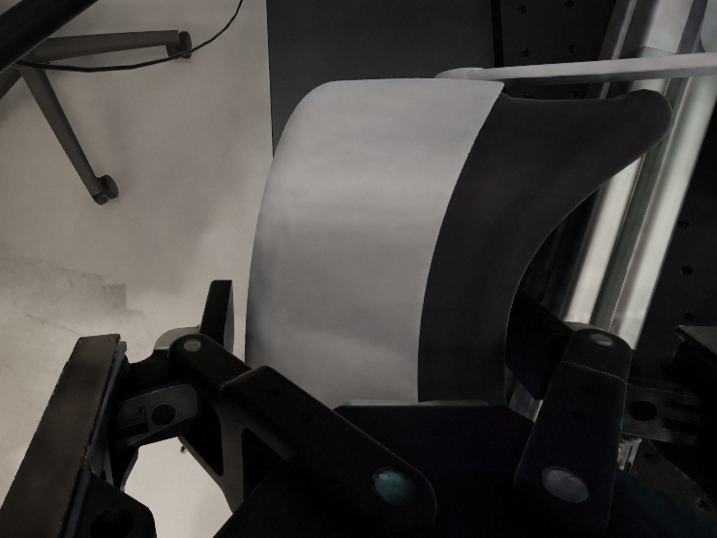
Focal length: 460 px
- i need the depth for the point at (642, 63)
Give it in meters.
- 0.146 meters
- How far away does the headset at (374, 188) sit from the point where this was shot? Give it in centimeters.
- 12.9 centimeters
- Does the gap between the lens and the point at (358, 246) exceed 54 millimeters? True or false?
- True
